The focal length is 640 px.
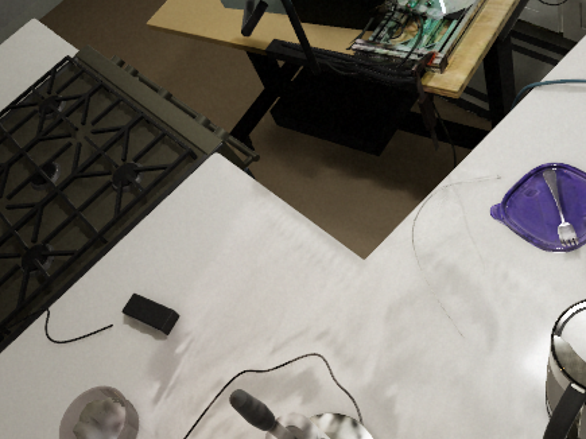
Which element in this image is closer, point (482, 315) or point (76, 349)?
point (482, 315)

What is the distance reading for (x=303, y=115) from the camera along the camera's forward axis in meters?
2.494

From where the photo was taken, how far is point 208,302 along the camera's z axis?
1302 millimetres

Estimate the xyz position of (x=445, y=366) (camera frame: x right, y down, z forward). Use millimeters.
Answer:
(251, 243, 1062)

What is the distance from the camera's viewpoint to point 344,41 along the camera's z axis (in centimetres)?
188.7

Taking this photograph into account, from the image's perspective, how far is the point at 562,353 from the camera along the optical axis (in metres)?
0.779

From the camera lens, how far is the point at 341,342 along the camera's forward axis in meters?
1.151

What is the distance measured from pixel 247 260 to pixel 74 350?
1.350ft

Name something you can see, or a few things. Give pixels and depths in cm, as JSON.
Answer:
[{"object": "purple food container lid", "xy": [575, 198], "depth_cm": 114.1}, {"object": "transparent round container", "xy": [131, 430], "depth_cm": 117.1}]

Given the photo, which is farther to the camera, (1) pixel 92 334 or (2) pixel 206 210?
(2) pixel 206 210

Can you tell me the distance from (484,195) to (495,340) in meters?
0.290

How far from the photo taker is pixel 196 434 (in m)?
1.152

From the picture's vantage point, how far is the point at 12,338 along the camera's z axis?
142.8 centimetres

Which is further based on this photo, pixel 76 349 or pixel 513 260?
pixel 76 349

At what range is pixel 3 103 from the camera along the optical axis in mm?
1997

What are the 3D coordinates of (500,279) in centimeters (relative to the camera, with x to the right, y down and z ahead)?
(35.9, 10.4, 111.1)

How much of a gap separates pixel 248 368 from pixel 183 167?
569 millimetres

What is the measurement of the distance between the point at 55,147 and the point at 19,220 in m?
0.268
